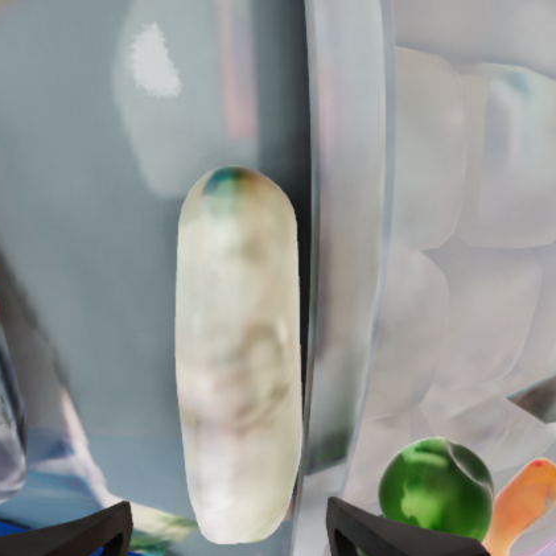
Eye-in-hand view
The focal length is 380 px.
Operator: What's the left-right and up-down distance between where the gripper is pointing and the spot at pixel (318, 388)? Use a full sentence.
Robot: Aiming the tool tip at the spot at pixel (318, 388) without moving forward requires 1.7 inches to the right and 1.5 inches up.
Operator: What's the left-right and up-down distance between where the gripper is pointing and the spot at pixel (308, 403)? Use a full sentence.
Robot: Aiming the tool tip at the spot at pixel (308, 403) without moving forward requires 1.6 inches to the right and 1.1 inches up.
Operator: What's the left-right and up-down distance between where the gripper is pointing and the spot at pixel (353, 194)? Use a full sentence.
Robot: Aiming the tool tip at the spot at pixel (353, 194) without moving forward requires 1.9 inches to the right and 5.0 inches up.
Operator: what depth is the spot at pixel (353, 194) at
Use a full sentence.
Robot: Along the camera's viewing axis, the spot at pixel (353, 194) is 5.5 inches out.
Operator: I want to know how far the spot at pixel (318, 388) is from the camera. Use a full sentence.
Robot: The spot at pixel (318, 388) sits 6.9 inches from the camera.
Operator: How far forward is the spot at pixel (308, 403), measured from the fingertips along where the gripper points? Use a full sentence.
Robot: Depth-wise, along the approach, the spot at pixel (308, 403) lies in front of the fingers by 2.3 inches.
